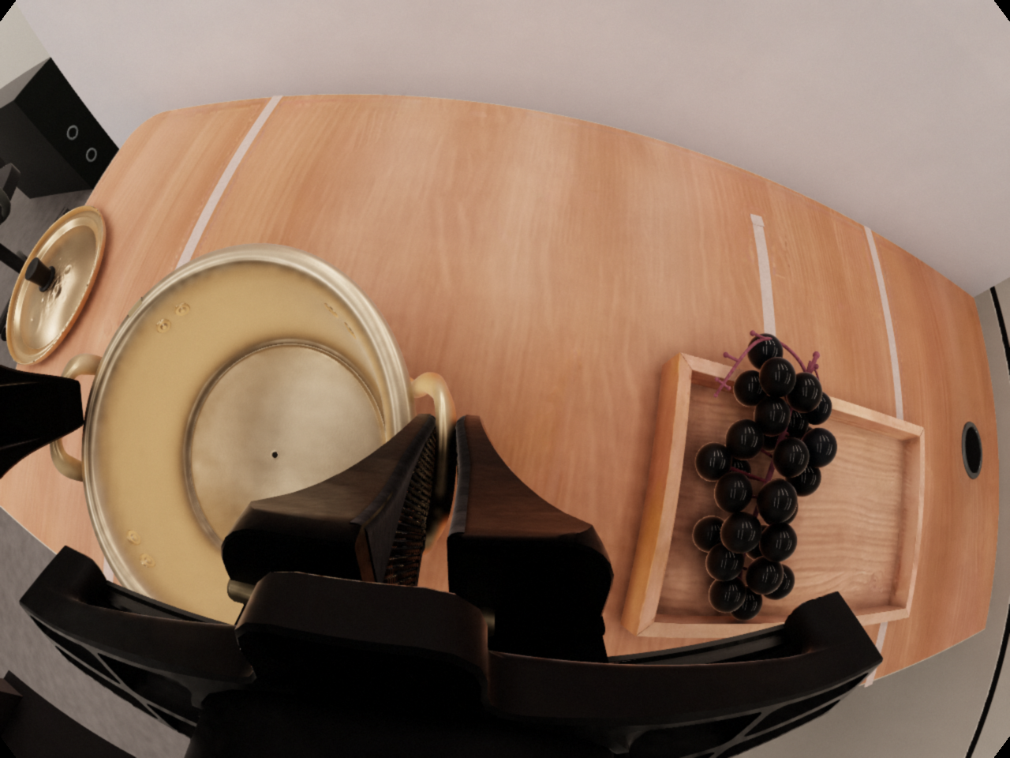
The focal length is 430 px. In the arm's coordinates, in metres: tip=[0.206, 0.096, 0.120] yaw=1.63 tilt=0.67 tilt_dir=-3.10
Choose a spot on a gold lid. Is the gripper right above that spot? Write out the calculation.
Gold lid: at (53, 275)
Where the gripper would land: (460, 466)
Offset right in the image: about -0.402 m
Offset up in the image: about 0.126 m
Image right, in the arm's axes = (cos(yaw), sin(yaw)) = (cos(1.63), sin(1.63)) = (-0.059, 0.998)
Image up, in the arm's axes = (-sin(yaw), cos(yaw)) = (-0.998, -0.059)
Move = offset right * image right + offset up * image up = -0.402 * (-0.059, 0.998) + 0.126 * (-0.998, -0.059) = (-0.102, -0.409) m
Goal = tip + move = (0.206, 0.096) + (-0.102, -0.409) = (0.104, -0.313) m
Length of the move = sqrt((-0.102)^2 + (-0.409)^2) = 0.422 m
Lined up (within 0.02 m)? 0.422 >= 0.02, so no
